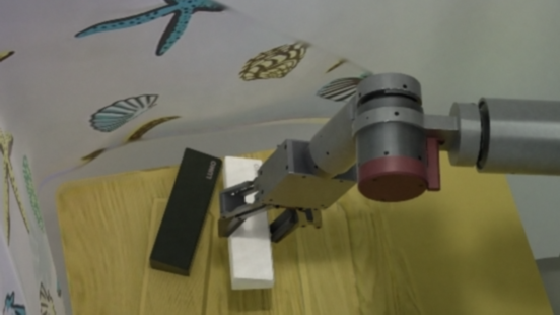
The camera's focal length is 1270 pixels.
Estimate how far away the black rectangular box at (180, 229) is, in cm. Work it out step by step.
Actual size ≈ 16.1 cm
Endpoints: (167, 272), (206, 154)
Size in the image = √((206 − 167)² + (272 − 154)²) = 124 px
Depth = focal length × actual size ÷ size in the image = 1270 × 16.1 ÷ 124 = 164.9 cm
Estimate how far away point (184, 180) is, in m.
1.60
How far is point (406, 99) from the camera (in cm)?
117.9
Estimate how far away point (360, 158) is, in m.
1.17
